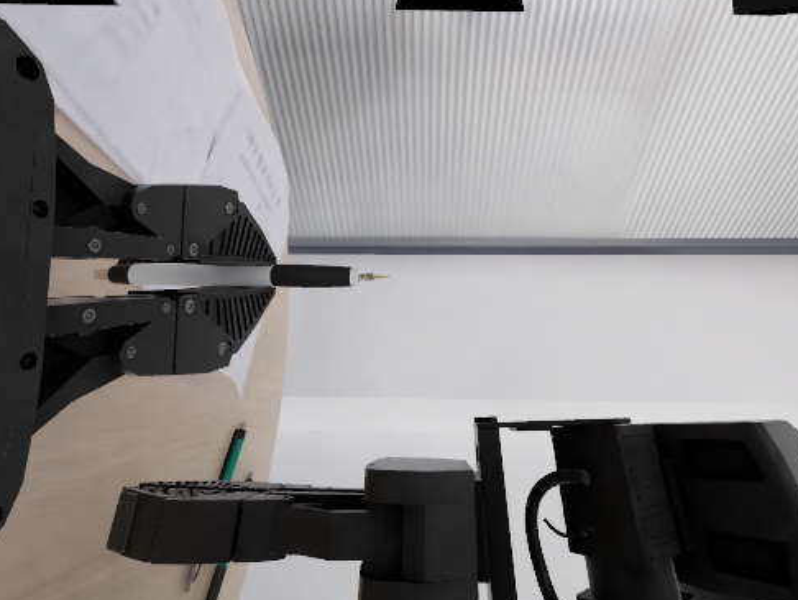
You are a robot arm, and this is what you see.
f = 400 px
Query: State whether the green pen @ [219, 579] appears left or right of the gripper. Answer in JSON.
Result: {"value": "left"}
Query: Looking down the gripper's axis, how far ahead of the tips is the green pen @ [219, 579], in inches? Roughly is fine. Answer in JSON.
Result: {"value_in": 9}
